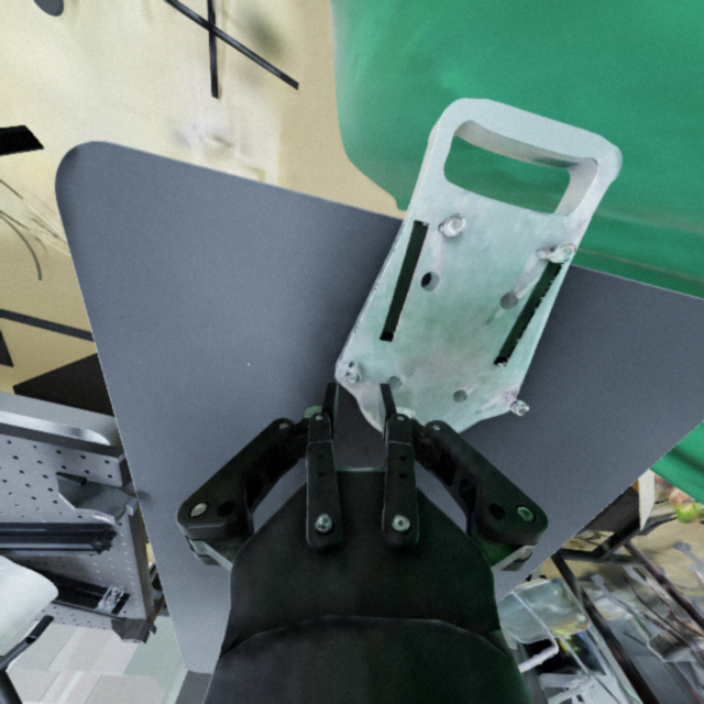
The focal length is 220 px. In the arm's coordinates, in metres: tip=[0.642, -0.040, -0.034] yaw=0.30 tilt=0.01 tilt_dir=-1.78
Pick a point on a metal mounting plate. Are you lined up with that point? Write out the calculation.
Metal mounting plate: at (424, 328)
Where the gripper would land: (357, 378)
Gap right in the image ~ 0.060 m
Gap up in the image ~ 0.037 m
Image right, in the arm's axes = (cos(yaw), sin(yaw)) = (cos(0.30), sin(0.30)) = (0.955, 0.296)
Image up, in the arm's axes = (-sin(yaw), cos(yaw)) = (-0.296, 0.955)
Move = gap right * image right + gap up * image up = 0.060 * (0.955, 0.296) + 0.037 * (-0.296, 0.955) = (0.046, 0.053) m
Target = tip + move = (0.642, -0.040) + (0.046, 0.053) = (0.688, 0.013) m
Distance to move = sqrt(0.046**2 + 0.053**2) = 0.070 m
Lined up (within 0.02 m)? 0.070 >= 0.02, so no
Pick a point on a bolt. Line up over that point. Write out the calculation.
Bolt: at (550, 253)
Where the gripper would land: (357, 378)
Gap right in the image ~ 0.135 m
Gap up in the image ~ 0.098 m
Image right, in the arm's axes = (cos(yaw), sin(yaw)) = (cos(0.30), sin(0.30)) = (0.955, 0.296)
Image up, in the arm's axes = (-sin(yaw), cos(yaw)) = (-0.296, 0.955)
Move = gap right * image right + gap up * image up = 0.135 * (0.955, 0.296) + 0.098 * (-0.296, 0.955) = (0.100, 0.134) m
Target = tip + move = (0.642, -0.040) + (0.100, 0.134) = (0.742, 0.094) m
Distance to move = sqrt(0.100**2 + 0.134**2) = 0.167 m
Lined up before moving (within 0.02 m)? 0.167 >= 0.02, so no
